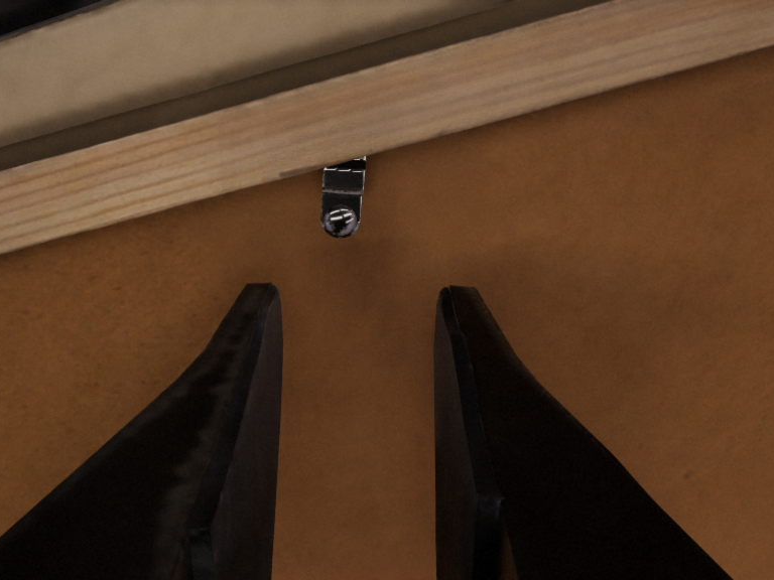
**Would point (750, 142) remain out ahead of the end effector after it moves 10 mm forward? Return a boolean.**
true

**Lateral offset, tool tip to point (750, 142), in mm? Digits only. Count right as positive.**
+71

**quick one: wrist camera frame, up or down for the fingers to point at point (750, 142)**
up

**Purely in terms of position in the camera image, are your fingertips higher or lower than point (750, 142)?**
lower

